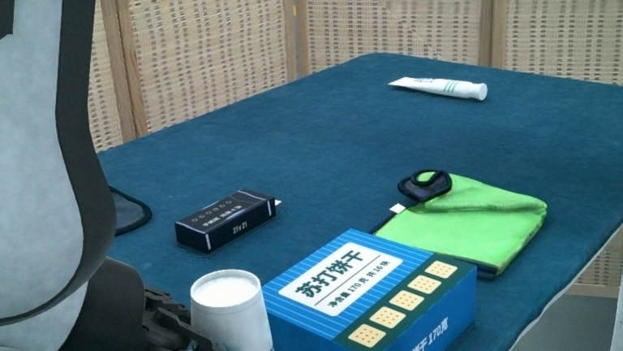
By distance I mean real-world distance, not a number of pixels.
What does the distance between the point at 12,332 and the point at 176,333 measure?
0.118 meters

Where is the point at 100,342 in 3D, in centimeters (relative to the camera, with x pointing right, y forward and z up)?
(-13.1, 44.4, -10.4)

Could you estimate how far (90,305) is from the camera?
0.436 m

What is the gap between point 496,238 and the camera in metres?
0.765

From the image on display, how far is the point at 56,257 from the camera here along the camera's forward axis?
29.3 cm

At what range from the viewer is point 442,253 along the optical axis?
0.742 m

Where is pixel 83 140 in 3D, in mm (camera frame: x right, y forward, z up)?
(-93, 291, 14)

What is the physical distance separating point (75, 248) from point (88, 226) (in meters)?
0.010

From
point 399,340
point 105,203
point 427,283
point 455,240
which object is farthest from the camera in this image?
point 455,240

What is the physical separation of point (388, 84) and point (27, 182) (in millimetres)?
1100

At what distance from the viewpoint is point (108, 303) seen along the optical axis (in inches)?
17.50

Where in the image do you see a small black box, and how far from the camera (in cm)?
(221,218), 81.3 cm

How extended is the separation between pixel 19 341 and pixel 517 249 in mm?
511

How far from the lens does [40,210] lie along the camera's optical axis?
28.2cm

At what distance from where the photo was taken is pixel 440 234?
0.778 m

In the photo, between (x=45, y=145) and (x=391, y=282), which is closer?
(x=45, y=145)

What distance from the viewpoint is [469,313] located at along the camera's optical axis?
0.641 meters

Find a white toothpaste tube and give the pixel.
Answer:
(423,85)

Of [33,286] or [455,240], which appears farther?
[455,240]
